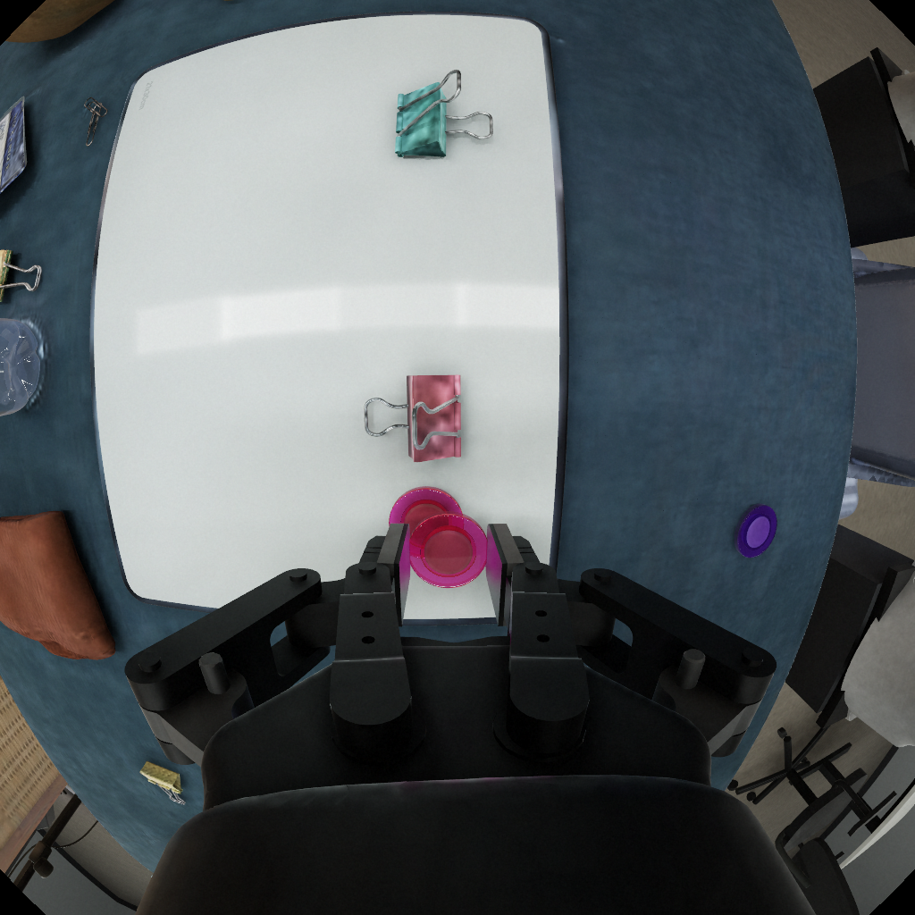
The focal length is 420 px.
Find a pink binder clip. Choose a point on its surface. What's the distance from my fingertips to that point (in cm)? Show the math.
Where the fingertips would meet: pixel (448, 555), depth ~ 15.1 cm
Pink binder clip: pixel (427, 400), depth ~ 15.4 cm
Forward = object depth - fingertip depth = 15.4 - 15.1 = 0.3 cm
Right of the fingertips ~ -0.8 cm
Down from the fingertips ~ -5.6 cm
Total distance = sqrt(forward**2 + right**2 + down**2) = sqrt(0.3**2 + (-0.8)**2 + (-5.6)**2) = 5.7 cm
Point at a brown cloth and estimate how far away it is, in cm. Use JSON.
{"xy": [46, 606], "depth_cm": 15.0}
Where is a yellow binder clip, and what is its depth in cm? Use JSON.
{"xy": [170, 776], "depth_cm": 20.8}
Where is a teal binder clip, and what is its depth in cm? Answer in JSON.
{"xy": [425, 104], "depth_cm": 12.9}
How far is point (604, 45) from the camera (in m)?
0.14
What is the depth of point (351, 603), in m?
0.08
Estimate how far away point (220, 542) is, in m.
0.17
